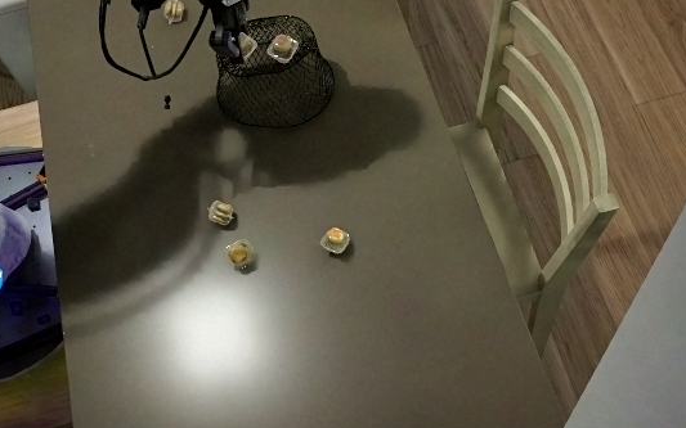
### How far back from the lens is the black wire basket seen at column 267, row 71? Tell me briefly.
Around 1.25 m.

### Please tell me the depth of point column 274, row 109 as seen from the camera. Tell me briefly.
Around 1.35 m.

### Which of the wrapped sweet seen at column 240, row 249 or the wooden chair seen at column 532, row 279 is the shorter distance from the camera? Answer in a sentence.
The wrapped sweet is closest.

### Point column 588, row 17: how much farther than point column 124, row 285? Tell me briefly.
About 1.28 m further away.

